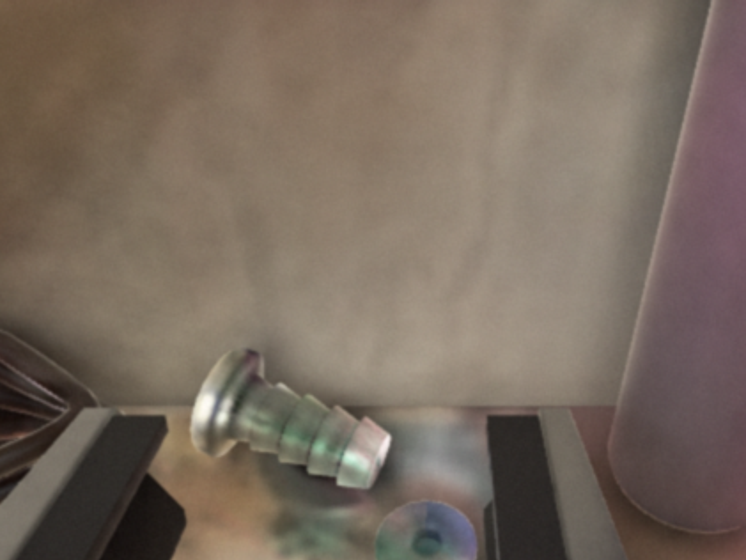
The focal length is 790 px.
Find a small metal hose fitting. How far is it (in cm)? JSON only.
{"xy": [233, 388], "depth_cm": 14.6}
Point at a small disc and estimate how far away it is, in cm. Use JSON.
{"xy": [419, 536], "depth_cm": 14.1}
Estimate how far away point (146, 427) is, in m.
0.110
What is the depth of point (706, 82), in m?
0.097
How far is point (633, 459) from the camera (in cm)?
14.1
